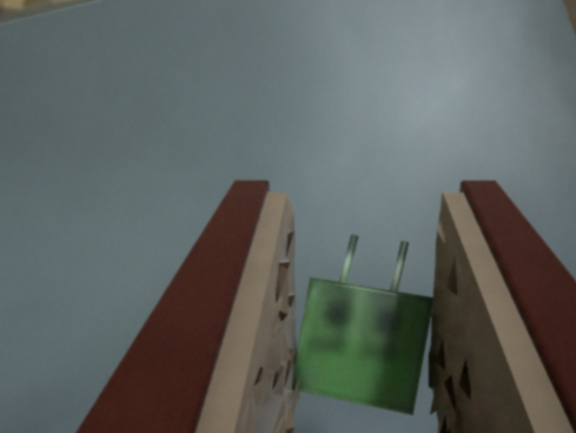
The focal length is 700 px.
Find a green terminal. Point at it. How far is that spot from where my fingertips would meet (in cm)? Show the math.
Where the fingertips would meet: at (362, 290), depth ≈ 7.3 cm
Green terminal: at (346, 338), depth ≈ 7.0 cm
Forward = object depth - fingertip depth = 7.0 - 7.3 = -0.3 cm
Right of the fingertips ≈ -0.2 cm
Down from the fingertips ≈ 0.4 cm
Straight-line distance = sqrt(forward^2 + right^2 + down^2) = sqrt((-0.3)^2 + (-0.2)^2 + 0.4^2) = 0.5 cm
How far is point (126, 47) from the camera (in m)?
0.13
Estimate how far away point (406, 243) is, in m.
0.07
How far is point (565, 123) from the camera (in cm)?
13.0
